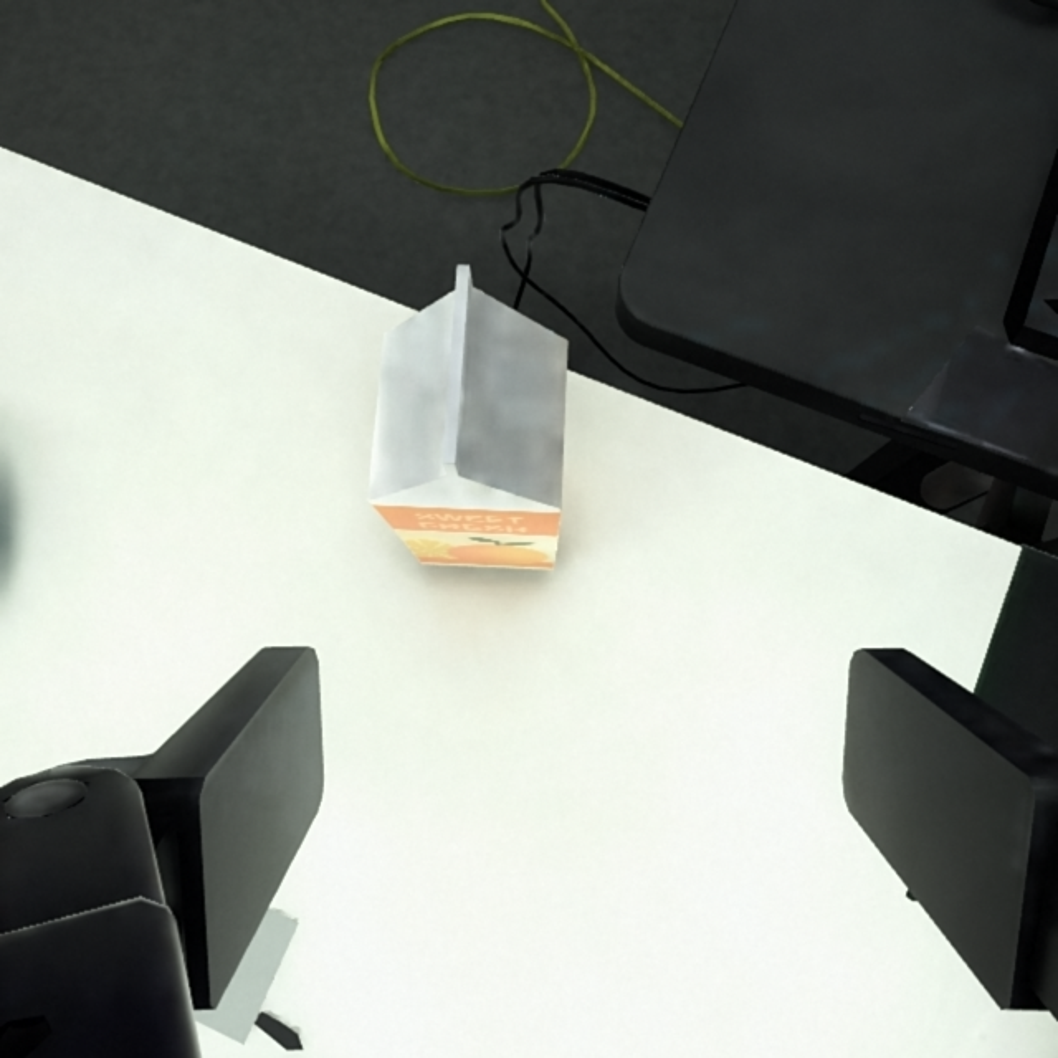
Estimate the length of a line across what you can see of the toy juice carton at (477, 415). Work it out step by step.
Real size ≈ 3.9 cm
Opposite edges: (377, 411), (565, 419)
Size in the image = √((565 − 377)² + (419 − 411)²) = 188 px
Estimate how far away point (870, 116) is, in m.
0.31
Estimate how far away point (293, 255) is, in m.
1.13
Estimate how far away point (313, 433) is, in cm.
24.6
